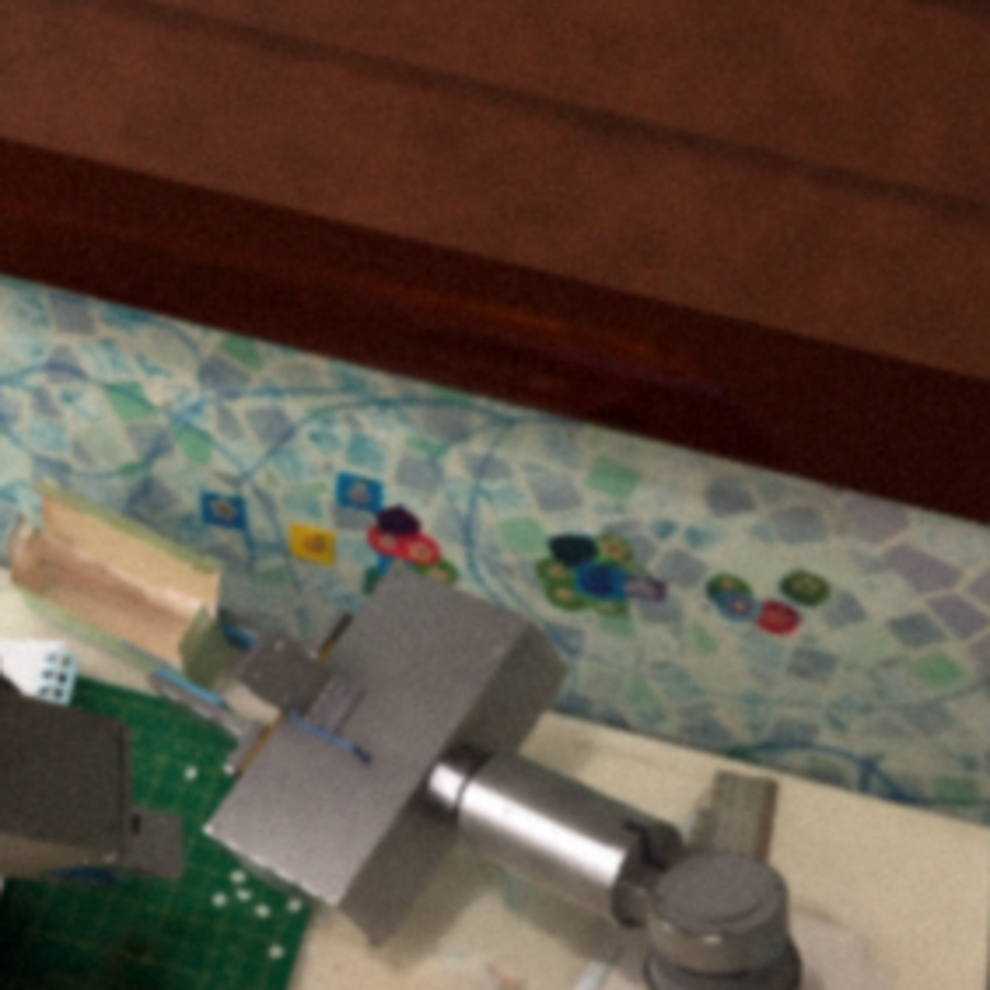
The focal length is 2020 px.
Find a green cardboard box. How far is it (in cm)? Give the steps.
Pixel: (145, 582)
Opposite edges: (9, 532), (226, 640)
Apparent size = √((226 - 9)² + (640 - 532)²) = 242 px
Real size ≈ 11.1 cm
Depth = focal length × real size / apparent size = 2020 × 11.1 / 242 = 92.7 cm
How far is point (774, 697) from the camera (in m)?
0.942
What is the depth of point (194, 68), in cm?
74.8
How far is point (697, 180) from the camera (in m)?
0.733
